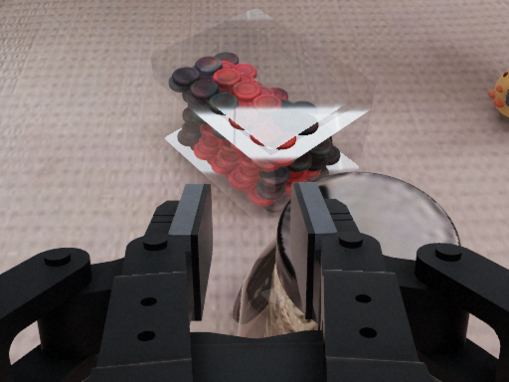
is the clear box @ x=323, y=161 more right than the gripper fingers
(yes/no)
Answer:
Yes.
To get my fingers lined up with the surface at x=387, y=218, which way and how far do I move sideways?
Answer:
Close to 5.2 cm right.
Horizontal and vertical move so the jaws point at the surface at x=282, y=283?
Answer:
Go 1.2 cm right and 4.3 cm down.
What is the distance that the fingertips are from the surface at x=402, y=205?
Answer:
roughly 8.5 cm
Going 30 cm along the direction the fingers point: short of the clear box @ x=323, y=161 still? (yes/no)
Answer:
No.
